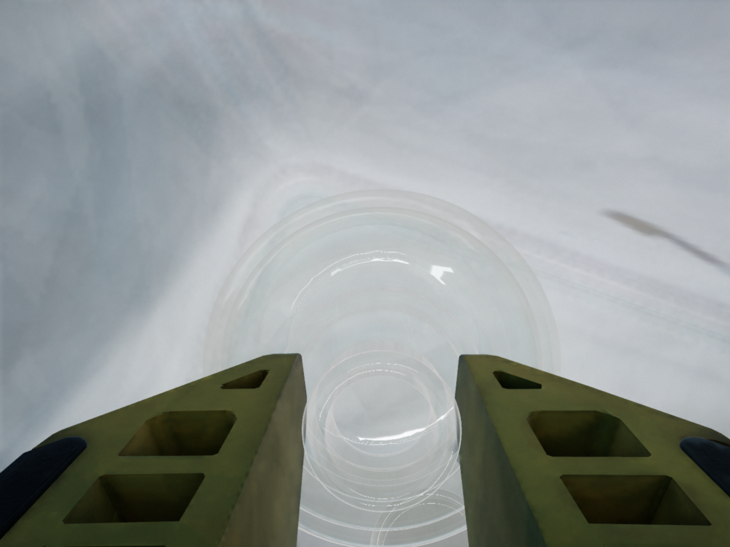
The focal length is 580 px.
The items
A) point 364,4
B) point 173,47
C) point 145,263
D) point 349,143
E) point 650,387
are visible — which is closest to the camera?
point 364,4

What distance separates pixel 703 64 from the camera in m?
0.086

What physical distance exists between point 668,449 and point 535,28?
6.5cm

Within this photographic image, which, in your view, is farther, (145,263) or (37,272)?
(145,263)

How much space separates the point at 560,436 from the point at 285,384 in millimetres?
37

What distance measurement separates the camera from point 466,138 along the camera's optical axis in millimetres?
143

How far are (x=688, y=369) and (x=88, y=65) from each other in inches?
8.26

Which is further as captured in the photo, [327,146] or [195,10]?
[327,146]

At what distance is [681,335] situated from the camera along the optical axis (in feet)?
0.692

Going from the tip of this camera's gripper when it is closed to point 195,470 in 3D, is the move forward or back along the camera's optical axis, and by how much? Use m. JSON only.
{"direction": "back", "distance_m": 0.037}

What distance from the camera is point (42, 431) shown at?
131 mm

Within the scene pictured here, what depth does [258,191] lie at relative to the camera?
21.2 centimetres

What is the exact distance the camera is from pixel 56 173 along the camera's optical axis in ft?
0.349

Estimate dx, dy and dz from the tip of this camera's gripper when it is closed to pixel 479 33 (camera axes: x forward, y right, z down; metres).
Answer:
(0.002, 0.017, -0.059)

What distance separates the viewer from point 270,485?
7.0cm

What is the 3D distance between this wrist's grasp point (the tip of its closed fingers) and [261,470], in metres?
0.035

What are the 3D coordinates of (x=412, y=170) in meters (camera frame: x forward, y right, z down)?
(0.183, 0.015, -0.032)

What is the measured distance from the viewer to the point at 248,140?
0.179m

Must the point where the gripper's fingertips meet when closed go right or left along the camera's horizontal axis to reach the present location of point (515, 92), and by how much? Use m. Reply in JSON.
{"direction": "right", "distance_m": 0.027}

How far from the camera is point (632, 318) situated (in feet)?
0.694

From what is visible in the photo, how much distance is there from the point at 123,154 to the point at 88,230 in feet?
0.059

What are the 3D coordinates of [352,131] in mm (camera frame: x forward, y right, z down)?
(167, -4, -41)

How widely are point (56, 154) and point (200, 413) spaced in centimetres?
6.2

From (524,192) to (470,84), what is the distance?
0.189ft

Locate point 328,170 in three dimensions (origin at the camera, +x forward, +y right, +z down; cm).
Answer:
(21.4, -1.3, -3.8)

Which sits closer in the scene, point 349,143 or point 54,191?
point 54,191

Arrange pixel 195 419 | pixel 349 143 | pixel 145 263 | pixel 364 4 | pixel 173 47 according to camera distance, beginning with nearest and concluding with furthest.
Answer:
pixel 195 419, pixel 364 4, pixel 173 47, pixel 145 263, pixel 349 143
